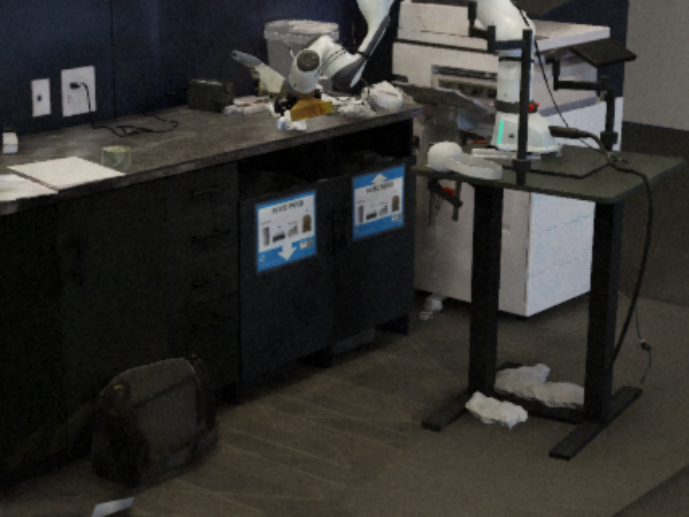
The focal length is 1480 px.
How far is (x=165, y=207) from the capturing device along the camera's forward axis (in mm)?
4371

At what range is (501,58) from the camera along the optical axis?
4531mm

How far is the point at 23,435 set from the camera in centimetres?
411.4

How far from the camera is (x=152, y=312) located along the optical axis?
441.3cm

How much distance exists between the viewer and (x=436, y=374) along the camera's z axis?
509.2 cm

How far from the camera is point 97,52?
4.854 meters

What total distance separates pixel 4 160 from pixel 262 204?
822mm

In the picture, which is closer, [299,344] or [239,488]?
[239,488]

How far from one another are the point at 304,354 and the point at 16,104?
125.7cm

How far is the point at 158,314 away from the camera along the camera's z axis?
4.435 metres

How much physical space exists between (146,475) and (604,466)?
1.337 m

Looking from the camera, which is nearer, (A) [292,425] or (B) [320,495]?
(B) [320,495]

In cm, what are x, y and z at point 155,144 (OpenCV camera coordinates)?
(-58.5, -35.3, 458.4)

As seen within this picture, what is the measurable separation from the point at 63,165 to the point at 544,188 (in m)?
1.389

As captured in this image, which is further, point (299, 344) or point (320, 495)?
point (299, 344)

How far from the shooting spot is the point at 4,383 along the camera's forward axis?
4025 millimetres

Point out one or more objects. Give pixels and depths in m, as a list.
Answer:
- black cabinetry [189, 236]: 4.474 m
- white paper sheet [70, 167]: 4.272 m
- bag [128, 414]: 4.155 m
- bin cabinet door [299, 260]: 4.889 m

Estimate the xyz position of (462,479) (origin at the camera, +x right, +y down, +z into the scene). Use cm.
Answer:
(34.0, 63.6, 426.3)
